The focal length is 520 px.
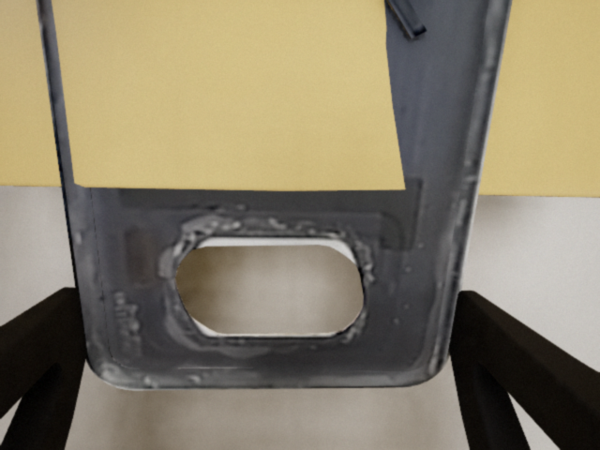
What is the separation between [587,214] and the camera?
0.555 feet

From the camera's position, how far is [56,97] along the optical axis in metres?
0.089

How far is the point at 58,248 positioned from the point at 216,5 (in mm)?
107

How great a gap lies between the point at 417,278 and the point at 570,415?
0.043m

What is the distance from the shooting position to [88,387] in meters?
0.181

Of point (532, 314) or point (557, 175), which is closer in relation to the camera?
point (557, 175)

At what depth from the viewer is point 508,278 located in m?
0.176

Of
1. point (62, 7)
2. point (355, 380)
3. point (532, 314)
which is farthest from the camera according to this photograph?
point (532, 314)

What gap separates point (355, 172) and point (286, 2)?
0.032 metres

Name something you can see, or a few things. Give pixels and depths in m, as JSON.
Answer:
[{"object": "thin black strip", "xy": [399, 7], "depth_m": 0.087}, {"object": "gray phone back cover", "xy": [128, 267], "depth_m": 0.104}]

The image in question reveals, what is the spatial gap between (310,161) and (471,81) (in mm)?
33

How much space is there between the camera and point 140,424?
18.9 centimetres

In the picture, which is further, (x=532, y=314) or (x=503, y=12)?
(x=532, y=314)

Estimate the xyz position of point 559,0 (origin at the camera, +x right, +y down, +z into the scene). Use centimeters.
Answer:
(4.5, -3.9, 9.0)

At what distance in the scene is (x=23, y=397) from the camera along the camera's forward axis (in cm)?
9.3

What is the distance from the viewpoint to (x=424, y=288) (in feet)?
0.358

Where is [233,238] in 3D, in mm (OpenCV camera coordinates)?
(-13, 3, 103)

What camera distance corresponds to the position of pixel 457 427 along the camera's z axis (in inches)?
7.84
